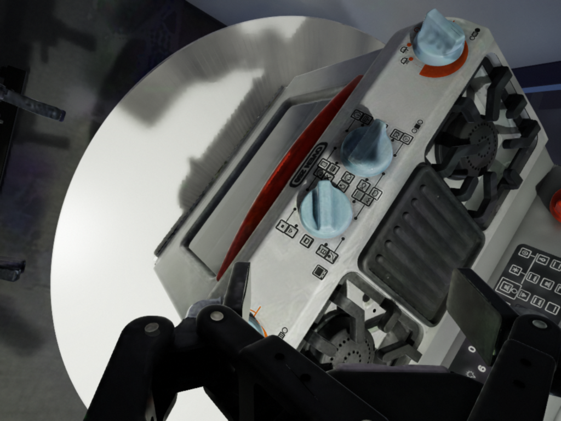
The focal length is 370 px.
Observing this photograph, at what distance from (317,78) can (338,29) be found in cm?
22.4

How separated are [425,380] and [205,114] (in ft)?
1.79

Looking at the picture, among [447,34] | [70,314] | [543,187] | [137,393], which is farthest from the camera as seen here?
[70,314]

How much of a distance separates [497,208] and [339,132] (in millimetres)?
187

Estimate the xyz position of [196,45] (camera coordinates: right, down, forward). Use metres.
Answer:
(-0.126, -0.249, 0.558)

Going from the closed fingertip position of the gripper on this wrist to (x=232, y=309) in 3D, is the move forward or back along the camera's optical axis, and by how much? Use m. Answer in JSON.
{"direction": "back", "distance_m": 0.051}

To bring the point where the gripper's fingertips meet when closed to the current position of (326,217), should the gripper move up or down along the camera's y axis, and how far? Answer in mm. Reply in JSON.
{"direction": "up", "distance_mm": 22}

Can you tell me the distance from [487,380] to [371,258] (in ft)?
0.68

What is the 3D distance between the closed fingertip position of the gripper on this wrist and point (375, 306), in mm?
198

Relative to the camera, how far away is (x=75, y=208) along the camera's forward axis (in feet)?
1.70

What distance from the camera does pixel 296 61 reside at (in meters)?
0.64

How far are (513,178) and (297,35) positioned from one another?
0.43m

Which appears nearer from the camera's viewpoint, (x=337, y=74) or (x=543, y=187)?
(x=543, y=187)

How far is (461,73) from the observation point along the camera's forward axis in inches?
12.22

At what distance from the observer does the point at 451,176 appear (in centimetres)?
36.2

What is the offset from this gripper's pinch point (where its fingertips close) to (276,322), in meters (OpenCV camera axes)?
(-0.034, 0.056, 0.101)

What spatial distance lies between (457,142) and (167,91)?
16.09 inches

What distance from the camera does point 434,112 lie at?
0.30 m

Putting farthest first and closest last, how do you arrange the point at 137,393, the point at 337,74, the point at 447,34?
the point at 337,74, the point at 447,34, the point at 137,393

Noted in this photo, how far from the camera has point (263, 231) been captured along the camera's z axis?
30.3 centimetres

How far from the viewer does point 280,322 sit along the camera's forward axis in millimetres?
274

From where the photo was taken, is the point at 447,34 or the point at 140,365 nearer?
the point at 140,365

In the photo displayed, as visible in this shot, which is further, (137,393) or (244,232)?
(244,232)

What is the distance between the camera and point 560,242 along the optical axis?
362 millimetres

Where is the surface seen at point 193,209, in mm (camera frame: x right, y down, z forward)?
(-140, -1, 594)

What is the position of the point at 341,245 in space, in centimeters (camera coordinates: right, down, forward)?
(4.6, 2.7, 28.3)

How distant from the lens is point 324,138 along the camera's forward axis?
0.32 meters
